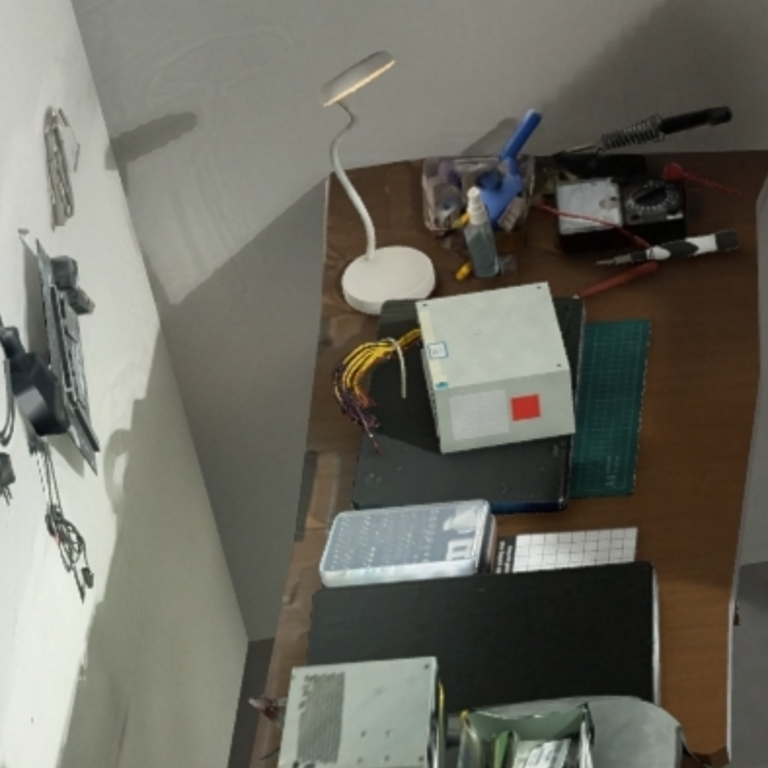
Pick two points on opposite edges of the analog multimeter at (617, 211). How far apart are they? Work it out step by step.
Real span ≈ 15.0 cm
Edges: (557, 218), (686, 205)
Span in the image = √((686 - 557)² + (218 - 205)²) = 130 px
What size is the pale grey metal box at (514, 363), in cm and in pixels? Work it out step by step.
Real span ≈ 14.6 cm
Edges: (431, 378), (565, 355)
Span in the image = √((565 - 431)² + (378 - 355)²) = 136 px
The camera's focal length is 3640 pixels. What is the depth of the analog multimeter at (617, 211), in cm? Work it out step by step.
Distance = focal length × real span / span in the image = 3640 × 15.0 / 130 = 420.0 cm
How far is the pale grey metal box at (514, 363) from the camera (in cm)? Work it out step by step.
Distance = focal length × real span / span in the image = 3640 × 14.6 / 136 = 390.8 cm
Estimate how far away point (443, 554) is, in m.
3.756
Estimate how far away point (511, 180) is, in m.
4.263
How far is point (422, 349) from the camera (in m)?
4.011
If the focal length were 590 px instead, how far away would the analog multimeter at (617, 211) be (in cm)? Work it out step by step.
Distance = focal length × real span / span in the image = 590 × 15.0 / 130 = 68.1 cm
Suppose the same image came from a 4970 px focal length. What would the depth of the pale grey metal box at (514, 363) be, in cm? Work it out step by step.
Distance = focal length × real span / span in the image = 4970 × 14.6 / 136 = 533.5 cm
